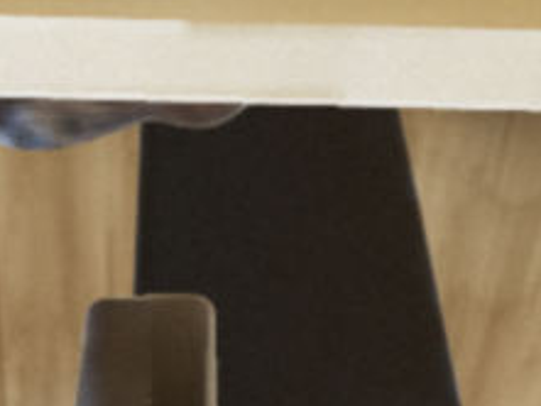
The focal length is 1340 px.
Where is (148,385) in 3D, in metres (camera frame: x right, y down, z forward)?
(-0.010, 0.016, 0.114)

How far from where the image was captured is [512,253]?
135.2 centimetres

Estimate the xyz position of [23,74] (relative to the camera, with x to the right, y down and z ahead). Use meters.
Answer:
(-0.027, -0.014, 0.146)

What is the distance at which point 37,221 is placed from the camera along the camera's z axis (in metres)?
1.29

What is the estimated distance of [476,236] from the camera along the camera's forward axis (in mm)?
1334

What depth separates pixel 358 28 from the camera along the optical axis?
144mm

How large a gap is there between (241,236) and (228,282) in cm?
1.8

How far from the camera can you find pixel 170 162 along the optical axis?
384mm

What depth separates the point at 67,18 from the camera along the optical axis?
14.1 centimetres

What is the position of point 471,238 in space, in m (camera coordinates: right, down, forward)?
(0.197, 0.034, 1.336)

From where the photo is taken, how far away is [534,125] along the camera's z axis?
1.25 metres

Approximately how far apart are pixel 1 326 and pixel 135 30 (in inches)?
50.34

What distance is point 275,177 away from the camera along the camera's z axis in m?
0.38

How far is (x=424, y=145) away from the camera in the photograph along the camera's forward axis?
49.39 inches
